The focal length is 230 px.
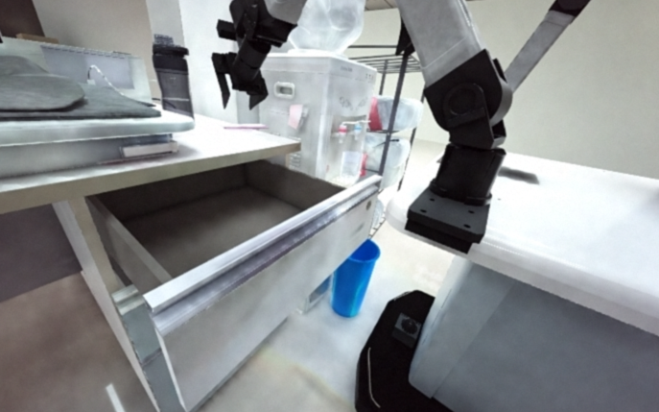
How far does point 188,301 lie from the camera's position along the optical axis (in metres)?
0.190

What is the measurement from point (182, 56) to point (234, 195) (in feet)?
1.148

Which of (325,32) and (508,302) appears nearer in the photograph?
(508,302)

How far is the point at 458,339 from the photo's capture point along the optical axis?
520mm

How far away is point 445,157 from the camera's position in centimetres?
28.3

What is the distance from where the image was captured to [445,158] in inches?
11.16

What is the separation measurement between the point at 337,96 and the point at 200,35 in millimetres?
505

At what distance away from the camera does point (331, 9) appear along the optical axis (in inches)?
22.91

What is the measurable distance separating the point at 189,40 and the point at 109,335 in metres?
1.089

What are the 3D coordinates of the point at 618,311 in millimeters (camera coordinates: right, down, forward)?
(258, 95, 225)

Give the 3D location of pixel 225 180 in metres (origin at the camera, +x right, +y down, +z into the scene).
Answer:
(-0.303, -0.076, 0.634)

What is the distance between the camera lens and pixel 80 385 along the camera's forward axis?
0.649 metres

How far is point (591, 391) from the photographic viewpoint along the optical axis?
450 millimetres

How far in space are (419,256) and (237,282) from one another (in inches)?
56.08

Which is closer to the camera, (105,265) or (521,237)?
(521,237)

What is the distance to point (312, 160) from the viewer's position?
2.293 feet

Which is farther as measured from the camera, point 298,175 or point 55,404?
point 55,404
